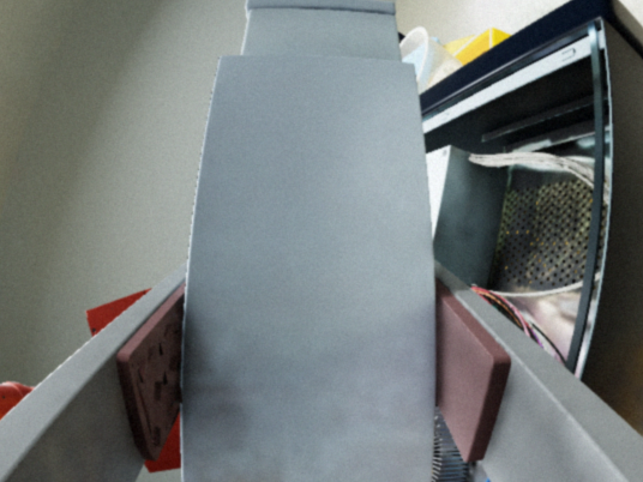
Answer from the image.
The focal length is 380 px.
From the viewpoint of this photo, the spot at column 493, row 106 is 0.233 m away.
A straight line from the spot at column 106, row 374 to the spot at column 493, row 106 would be 0.264 m long.
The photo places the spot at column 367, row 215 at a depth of 0.072 m.
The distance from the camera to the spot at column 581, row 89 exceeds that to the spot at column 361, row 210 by 0.104 m.
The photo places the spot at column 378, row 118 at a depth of 0.078 m.
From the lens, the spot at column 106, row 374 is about 0.041 m away.
